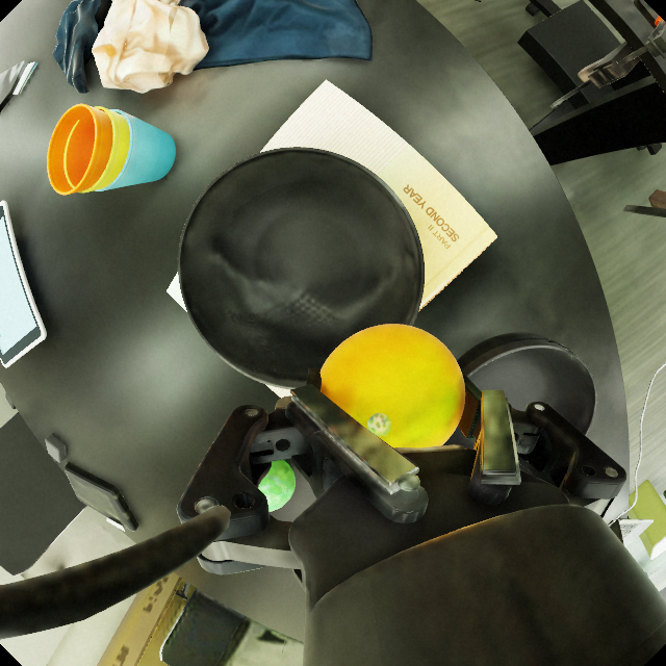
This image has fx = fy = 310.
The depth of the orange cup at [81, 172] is 20.2 cm.
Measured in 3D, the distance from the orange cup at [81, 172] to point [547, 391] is 51.5 cm.
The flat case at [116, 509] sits 54.8 cm from the camera.
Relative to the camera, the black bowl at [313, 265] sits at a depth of 24.6 cm.
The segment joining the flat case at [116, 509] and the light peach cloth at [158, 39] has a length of 88.0 cm.
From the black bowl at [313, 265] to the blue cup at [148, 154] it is 18.8 cm.
